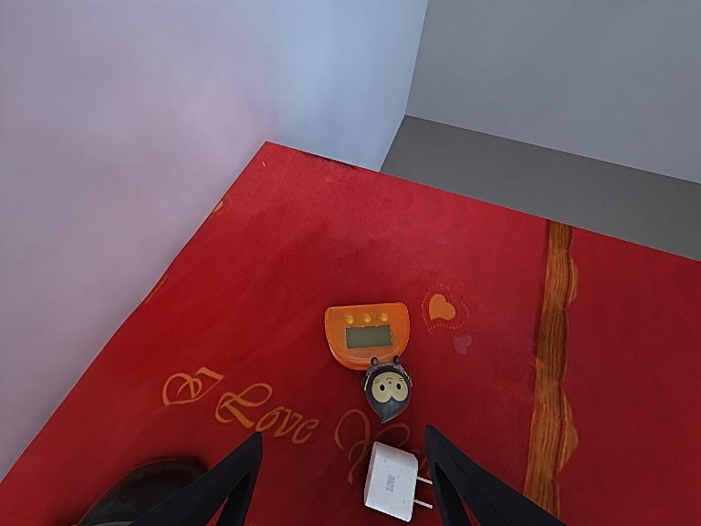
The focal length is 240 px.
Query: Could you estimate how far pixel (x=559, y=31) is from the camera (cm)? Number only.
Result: 99.2
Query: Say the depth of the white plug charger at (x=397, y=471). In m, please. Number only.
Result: 0.165
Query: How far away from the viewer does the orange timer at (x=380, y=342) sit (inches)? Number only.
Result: 7.3
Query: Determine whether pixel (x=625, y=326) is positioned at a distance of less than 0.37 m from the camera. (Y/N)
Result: Y
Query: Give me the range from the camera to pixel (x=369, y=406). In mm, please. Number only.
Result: 200
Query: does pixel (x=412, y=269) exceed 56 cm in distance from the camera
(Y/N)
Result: N
